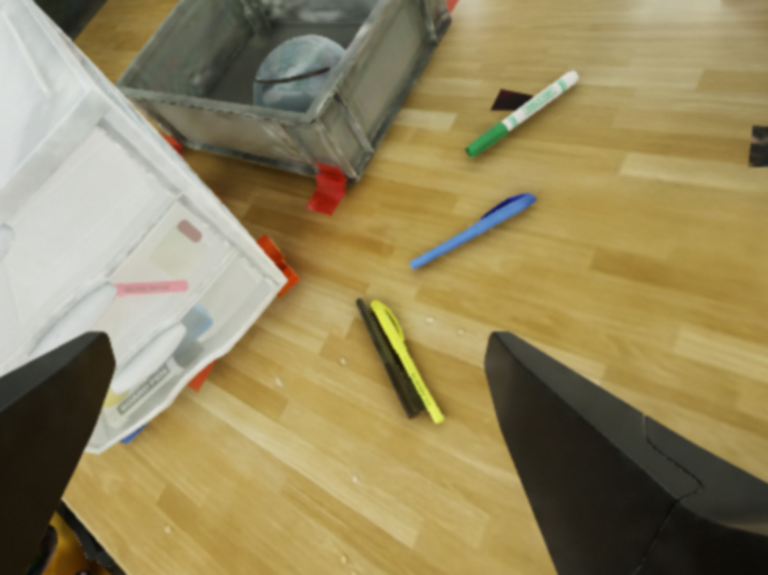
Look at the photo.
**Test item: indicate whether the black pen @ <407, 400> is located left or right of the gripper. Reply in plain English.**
For the black pen @ <407, 400>, it's right.

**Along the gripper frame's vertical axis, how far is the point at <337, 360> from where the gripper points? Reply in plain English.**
Shift 23.1 cm down.

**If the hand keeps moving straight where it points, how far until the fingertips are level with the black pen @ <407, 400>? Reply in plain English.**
Approximately 22.4 cm.

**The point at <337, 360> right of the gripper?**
yes

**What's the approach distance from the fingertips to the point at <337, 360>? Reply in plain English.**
The point at <337, 360> is 29.1 cm ahead.

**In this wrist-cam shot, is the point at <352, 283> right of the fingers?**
yes

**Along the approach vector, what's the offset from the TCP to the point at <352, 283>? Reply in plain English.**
Looks like 35.8 cm.

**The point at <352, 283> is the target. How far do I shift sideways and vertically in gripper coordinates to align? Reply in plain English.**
It's 3.6 cm right and 17.8 cm down in the gripper's frame.

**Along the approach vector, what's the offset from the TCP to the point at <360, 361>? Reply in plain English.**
28.1 cm from the fingertips.

